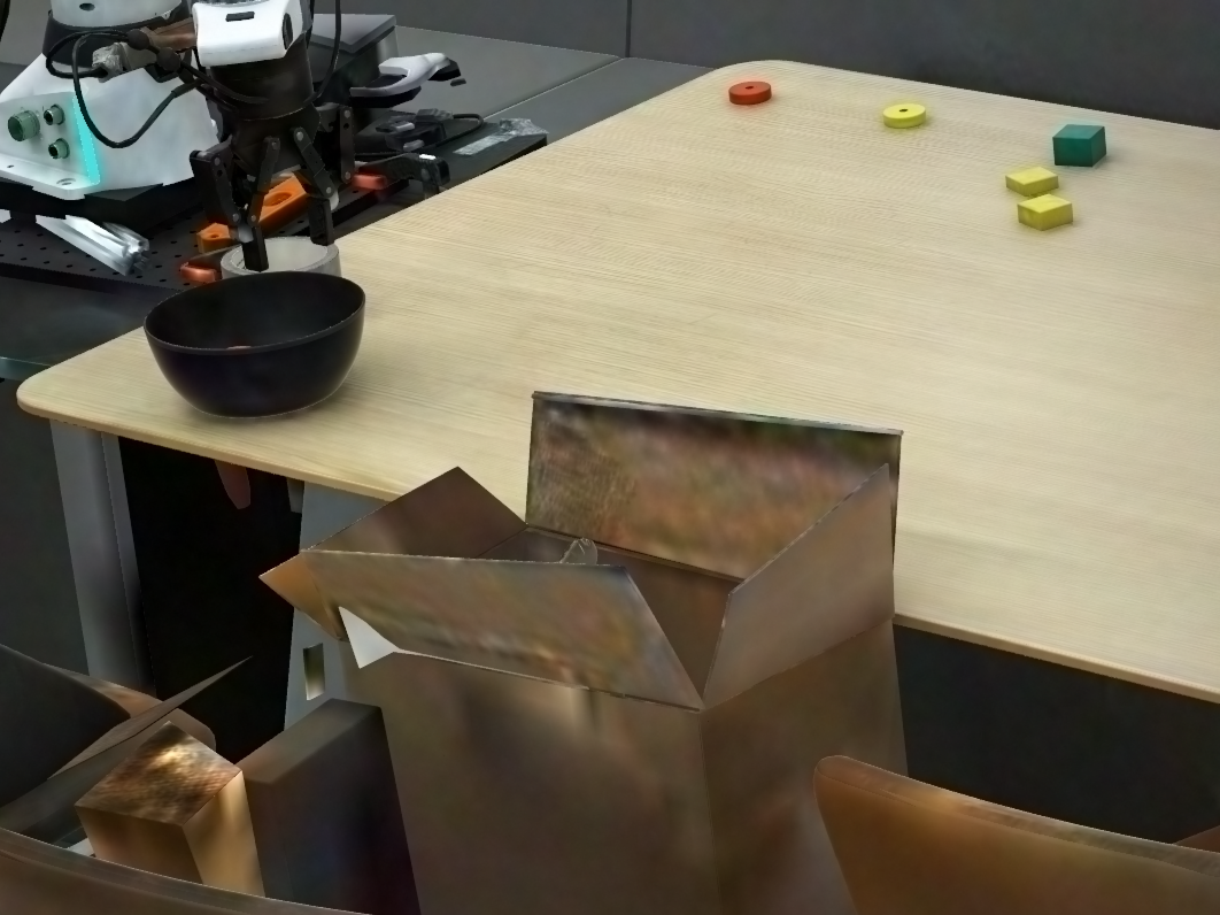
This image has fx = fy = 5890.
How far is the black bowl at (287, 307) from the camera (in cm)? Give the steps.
Real span: about 15.9 cm
Edges: (155, 360), (362, 330)
Apparent span = sqrt((362 - 155)^2 + (360 - 330)^2) = 209 px
Depth = focal length * real span / apparent span = 5890 * 15.9 / 209 = 448.1 cm
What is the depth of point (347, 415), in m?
4.438
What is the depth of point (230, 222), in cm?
441.6
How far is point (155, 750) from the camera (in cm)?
392.6
